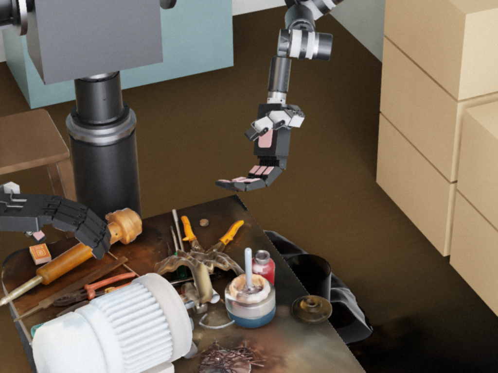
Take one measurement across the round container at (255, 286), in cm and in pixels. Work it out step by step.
Real size ≈ 11.2 cm
Opposite edges: (225, 288), (274, 286)
Size in pixels = √((274 − 225)² + (288 − 286)²) = 49 px
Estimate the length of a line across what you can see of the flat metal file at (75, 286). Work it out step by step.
Real size ≈ 32.6 cm
Opposite edges: (13, 321), (126, 258)
Size in pixels = √((126 − 13)² + (321 − 258)²) = 129 px
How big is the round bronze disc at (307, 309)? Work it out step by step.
Real size ≈ 9.3 cm
Opposite edges: (291, 309), (332, 309)
Size in pixels = 332 − 291 = 41 px
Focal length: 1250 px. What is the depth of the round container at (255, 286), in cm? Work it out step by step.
Depth = focal length × real size / size in pixels = 1250 × 11.2 / 49 = 285.7 cm
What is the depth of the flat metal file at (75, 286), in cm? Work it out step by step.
Depth = focal length × real size / size in pixels = 1250 × 32.6 / 129 = 315.9 cm
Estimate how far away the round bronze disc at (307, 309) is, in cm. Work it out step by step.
Depth = focal length × real size / size in pixels = 1250 × 9.3 / 41 = 283.5 cm
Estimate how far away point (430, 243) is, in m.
4.338
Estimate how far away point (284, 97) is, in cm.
311.9
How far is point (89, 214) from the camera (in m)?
2.837
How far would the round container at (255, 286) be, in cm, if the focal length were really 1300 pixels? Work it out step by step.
Depth = focal length × real size / size in pixels = 1300 × 11.2 / 49 = 297.1 cm
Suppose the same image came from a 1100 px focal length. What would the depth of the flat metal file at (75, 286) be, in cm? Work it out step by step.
Depth = focal length × real size / size in pixels = 1100 × 32.6 / 129 = 278.0 cm
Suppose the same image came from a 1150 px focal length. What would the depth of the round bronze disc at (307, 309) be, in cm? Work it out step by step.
Depth = focal length × real size / size in pixels = 1150 × 9.3 / 41 = 260.9 cm
